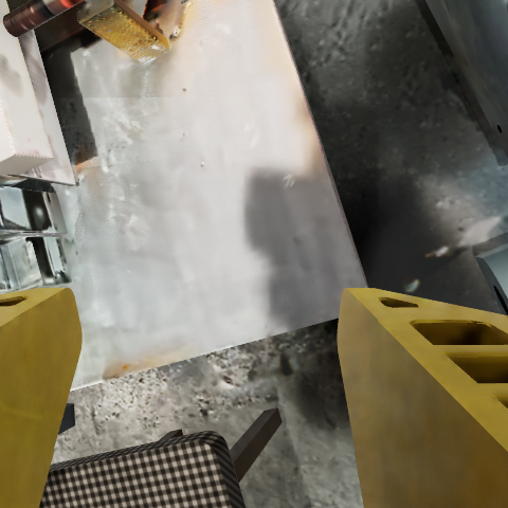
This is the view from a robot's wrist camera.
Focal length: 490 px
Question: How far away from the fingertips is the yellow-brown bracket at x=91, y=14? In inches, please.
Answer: 11.7

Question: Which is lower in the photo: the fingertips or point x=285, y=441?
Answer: point x=285, y=441

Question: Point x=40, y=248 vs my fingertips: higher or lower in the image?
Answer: higher

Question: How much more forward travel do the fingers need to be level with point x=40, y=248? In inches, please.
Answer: 10.5

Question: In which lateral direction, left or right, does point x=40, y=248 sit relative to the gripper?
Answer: left

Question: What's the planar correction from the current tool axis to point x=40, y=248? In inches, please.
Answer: left 6.3 / down 5.7

